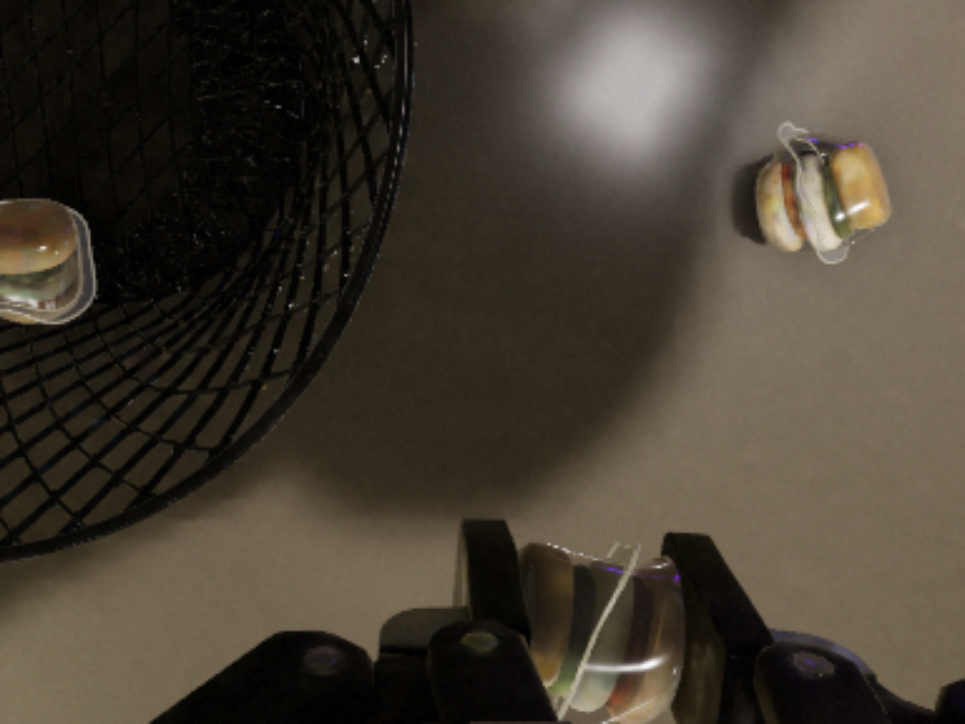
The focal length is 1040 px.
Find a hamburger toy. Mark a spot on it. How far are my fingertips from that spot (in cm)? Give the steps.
Where the fingertips would meet: pixel (577, 585), depth ≈ 16.8 cm
Hamburger toy: pixel (817, 177), depth ≈ 25.4 cm
Forward = object depth - fingertip depth = 25.4 - 16.8 = 8.6 cm
Right of the fingertips ≈ 7.6 cm
Down from the fingertips ≈ -8.5 cm
Distance = √(forward² + right² + down²) = √(8.6² + 7.6² + (-8.5)²) = 14.3 cm
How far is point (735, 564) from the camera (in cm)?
31.6
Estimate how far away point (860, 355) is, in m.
0.295
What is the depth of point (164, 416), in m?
0.300
